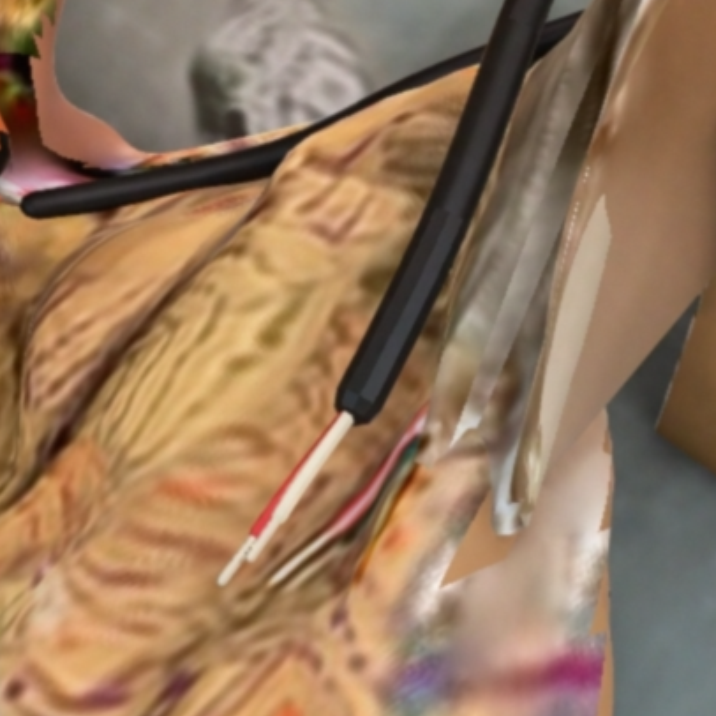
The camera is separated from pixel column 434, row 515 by 0.244 m.
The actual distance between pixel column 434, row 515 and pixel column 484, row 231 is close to 0.058 m.
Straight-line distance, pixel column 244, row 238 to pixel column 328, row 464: 0.046 m.
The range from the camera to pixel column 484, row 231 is 0.275 m.
